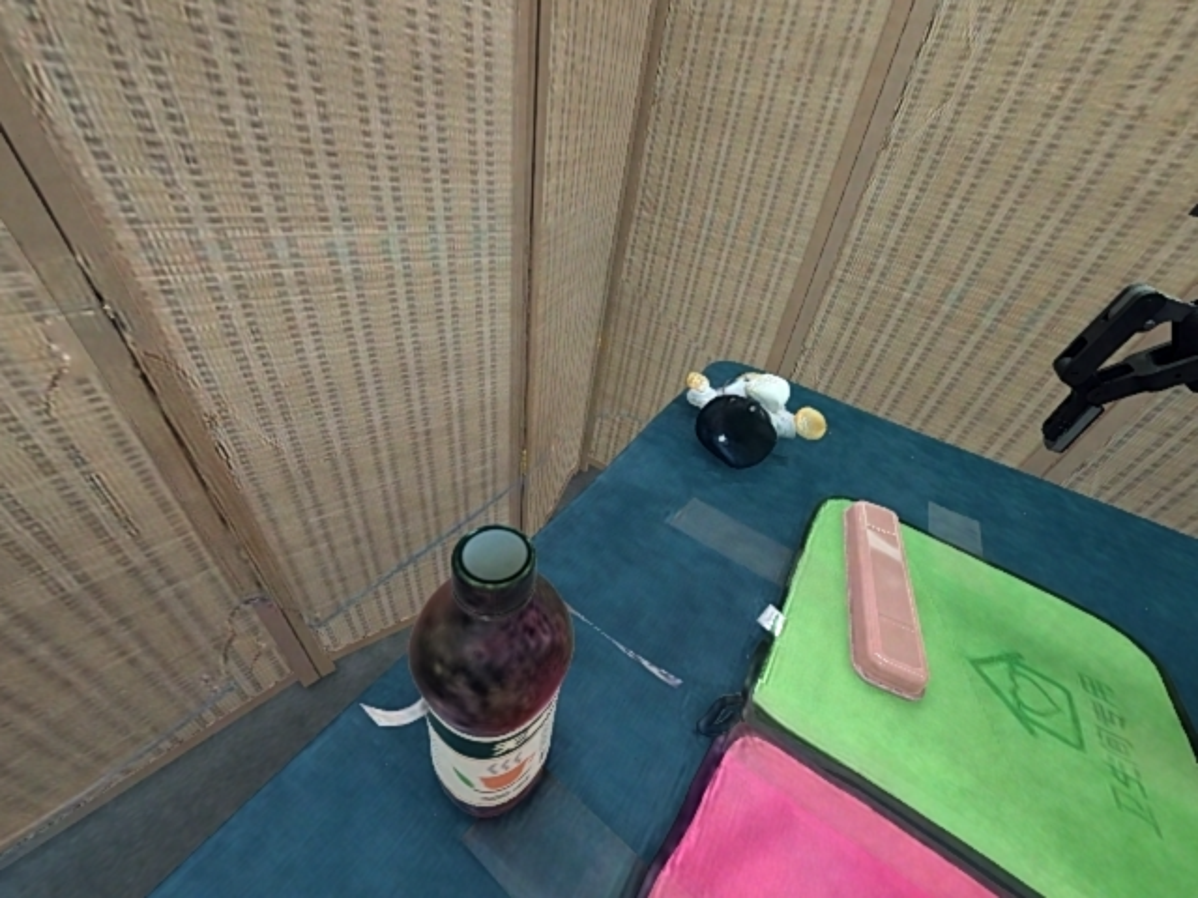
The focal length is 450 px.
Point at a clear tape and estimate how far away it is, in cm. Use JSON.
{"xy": [712, 534], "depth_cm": 44.2}
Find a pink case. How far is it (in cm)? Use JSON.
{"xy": [875, 633], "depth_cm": 34.6}
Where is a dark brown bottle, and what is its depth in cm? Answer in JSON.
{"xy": [498, 738], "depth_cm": 18.0}
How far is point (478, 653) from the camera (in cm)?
16.1
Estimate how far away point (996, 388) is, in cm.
84.7
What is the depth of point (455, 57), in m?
0.52
